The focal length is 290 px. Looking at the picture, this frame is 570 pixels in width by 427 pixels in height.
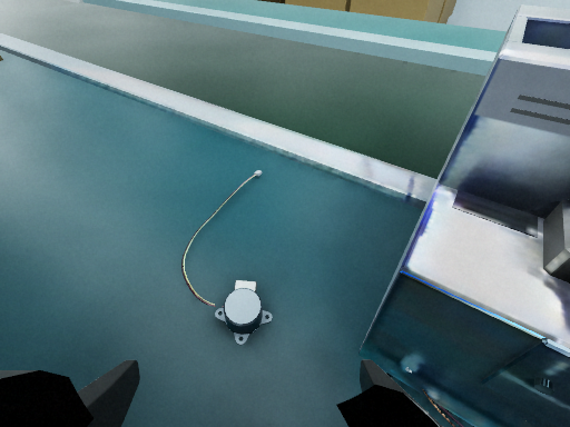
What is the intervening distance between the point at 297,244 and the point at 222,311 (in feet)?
0.26

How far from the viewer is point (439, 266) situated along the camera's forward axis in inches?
4.22

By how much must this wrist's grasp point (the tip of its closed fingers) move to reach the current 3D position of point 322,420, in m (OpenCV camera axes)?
(0.033, 0.046, 0.036)

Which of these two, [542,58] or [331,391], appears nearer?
[542,58]

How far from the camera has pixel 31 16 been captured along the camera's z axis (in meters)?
0.85

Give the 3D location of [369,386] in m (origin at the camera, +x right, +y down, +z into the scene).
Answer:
(0.029, 0.060, 0.100)

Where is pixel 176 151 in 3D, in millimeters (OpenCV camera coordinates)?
(-126, -72, 332)

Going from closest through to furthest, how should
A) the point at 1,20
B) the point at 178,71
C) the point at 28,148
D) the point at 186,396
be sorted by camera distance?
the point at 186,396
the point at 28,148
the point at 178,71
the point at 1,20

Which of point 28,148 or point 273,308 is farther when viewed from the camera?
point 28,148

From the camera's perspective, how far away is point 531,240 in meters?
0.12

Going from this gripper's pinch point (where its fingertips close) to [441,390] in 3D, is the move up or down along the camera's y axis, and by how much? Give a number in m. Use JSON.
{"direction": "down", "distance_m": 0.023}

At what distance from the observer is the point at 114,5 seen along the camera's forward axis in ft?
3.11

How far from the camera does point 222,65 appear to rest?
550mm

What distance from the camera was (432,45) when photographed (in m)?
0.57

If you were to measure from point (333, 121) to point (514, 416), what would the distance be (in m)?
0.34

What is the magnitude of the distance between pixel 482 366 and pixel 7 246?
32.4 cm

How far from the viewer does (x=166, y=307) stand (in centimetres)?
19.3

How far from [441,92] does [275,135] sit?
1.011ft

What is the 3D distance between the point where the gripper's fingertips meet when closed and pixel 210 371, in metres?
0.07

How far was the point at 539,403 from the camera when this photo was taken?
0.10m

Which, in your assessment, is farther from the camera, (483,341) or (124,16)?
(124,16)

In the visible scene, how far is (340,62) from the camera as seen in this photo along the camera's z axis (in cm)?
56.7

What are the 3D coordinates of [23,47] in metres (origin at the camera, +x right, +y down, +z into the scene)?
(-0.534, -0.341, 0.587)

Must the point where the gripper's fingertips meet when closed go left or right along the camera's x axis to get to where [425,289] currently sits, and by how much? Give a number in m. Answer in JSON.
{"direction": "right", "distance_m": 0.065}

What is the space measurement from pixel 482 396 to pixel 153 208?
26.2 centimetres

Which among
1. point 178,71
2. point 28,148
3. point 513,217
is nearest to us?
point 513,217

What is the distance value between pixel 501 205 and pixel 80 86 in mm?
590
